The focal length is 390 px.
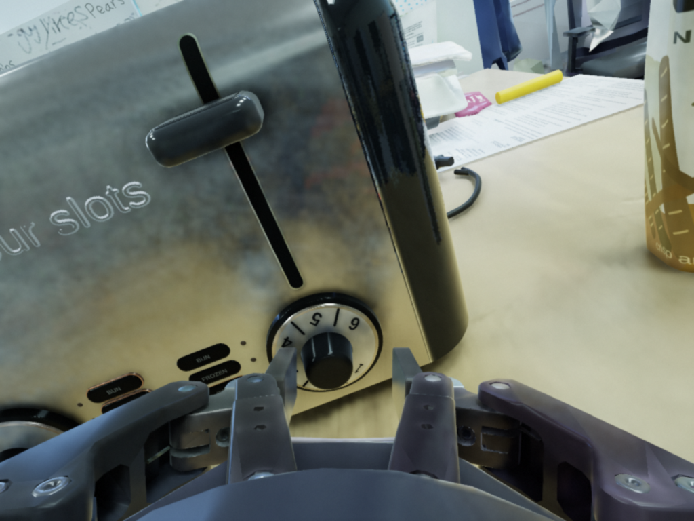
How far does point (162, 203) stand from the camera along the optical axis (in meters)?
0.138

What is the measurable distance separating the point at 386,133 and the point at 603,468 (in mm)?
114

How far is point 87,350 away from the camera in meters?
0.158

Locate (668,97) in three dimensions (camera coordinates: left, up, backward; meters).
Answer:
(-0.144, 0.073, -0.175)

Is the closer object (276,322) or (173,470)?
(173,470)

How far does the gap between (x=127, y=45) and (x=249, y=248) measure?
7.6 cm

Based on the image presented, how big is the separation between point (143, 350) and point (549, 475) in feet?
0.492

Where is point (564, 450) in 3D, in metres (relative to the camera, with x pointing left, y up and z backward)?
(-0.049, -0.042, -0.087)

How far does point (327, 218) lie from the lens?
0.149 metres

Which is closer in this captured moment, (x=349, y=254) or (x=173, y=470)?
(x=173, y=470)

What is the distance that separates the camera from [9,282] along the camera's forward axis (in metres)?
0.142

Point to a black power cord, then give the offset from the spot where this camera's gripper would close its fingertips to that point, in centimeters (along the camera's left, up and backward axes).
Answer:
(470, 201), offset (-10.9, 9.6, -17.6)

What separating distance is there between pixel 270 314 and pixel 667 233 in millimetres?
204

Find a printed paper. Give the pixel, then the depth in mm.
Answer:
[558, 102], 511 mm

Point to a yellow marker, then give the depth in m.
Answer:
(538, 84), 0.582 m

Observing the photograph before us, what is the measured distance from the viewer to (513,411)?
10.1 cm

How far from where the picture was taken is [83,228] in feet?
0.452

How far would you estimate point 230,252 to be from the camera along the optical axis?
14.9cm

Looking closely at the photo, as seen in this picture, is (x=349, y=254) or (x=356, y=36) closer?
(x=356, y=36)

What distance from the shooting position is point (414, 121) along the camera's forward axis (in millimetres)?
150
